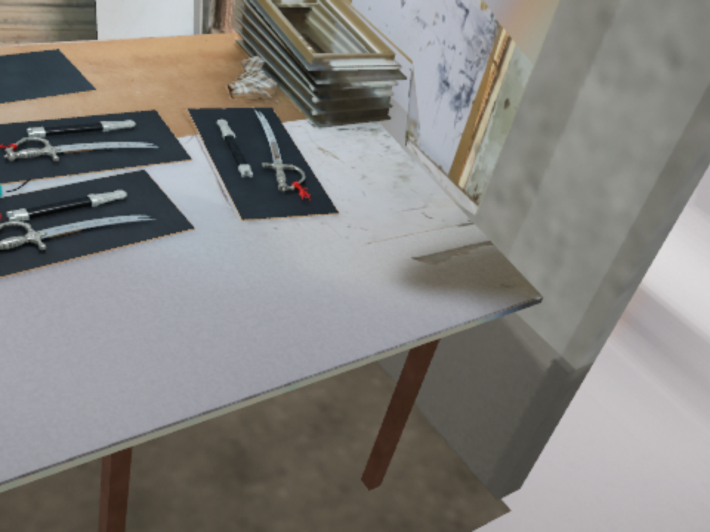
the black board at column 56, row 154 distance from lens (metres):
2.0
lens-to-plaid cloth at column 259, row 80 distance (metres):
2.4
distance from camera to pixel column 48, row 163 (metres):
1.9
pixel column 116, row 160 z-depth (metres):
2.0
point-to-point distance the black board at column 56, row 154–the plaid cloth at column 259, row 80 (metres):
0.7
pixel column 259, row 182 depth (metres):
2.1
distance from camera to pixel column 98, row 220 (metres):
1.8
